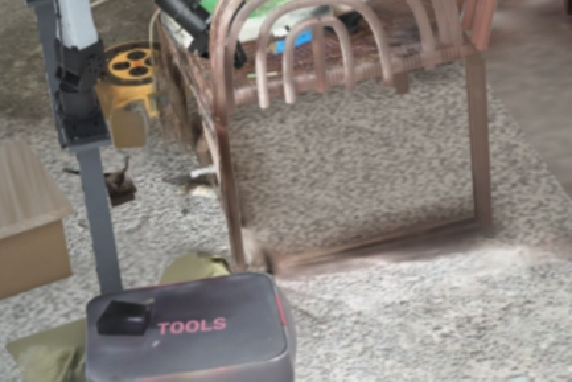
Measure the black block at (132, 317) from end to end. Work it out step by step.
Real span ≈ 9.3 cm
Edge pixels: (99, 317), (151, 317)
Span in the image = 151 - 99 = 52 px
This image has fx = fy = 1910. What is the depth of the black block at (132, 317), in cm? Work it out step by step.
Distance from the camera = focal length * real span / span in the image = 1910 * 9.3 / 52 = 341.6 cm
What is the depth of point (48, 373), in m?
3.512
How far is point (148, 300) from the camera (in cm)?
345.2
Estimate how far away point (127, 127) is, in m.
4.178
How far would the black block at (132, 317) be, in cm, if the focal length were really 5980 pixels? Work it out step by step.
Distance from the camera = focal length * real span / span in the image = 5980 * 9.3 / 52 = 1069.5 cm
